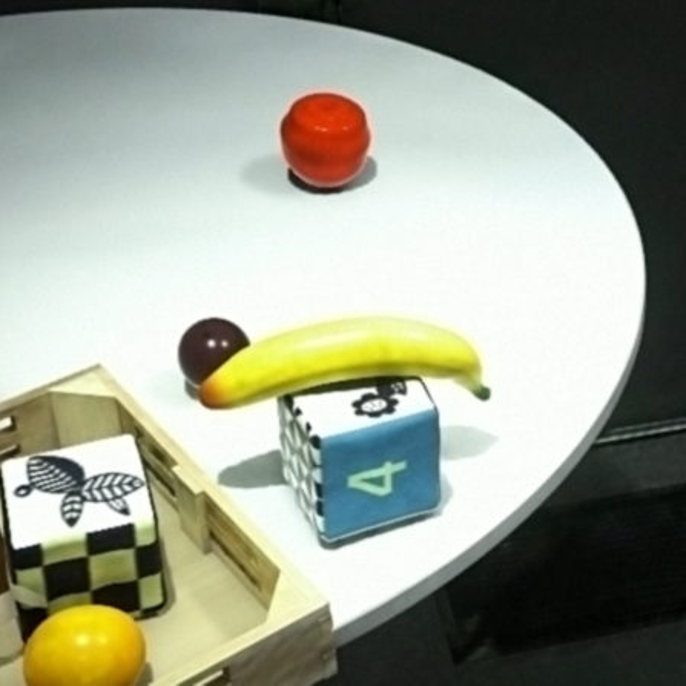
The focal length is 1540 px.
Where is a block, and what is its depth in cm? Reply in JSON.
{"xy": [361, 465], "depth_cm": 92.2}
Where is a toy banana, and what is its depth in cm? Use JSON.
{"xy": [295, 372], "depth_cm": 93.0}
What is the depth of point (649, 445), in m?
2.19
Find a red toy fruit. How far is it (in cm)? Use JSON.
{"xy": [321, 138], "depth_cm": 127.9}
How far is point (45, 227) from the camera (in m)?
1.27
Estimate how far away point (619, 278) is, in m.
1.21
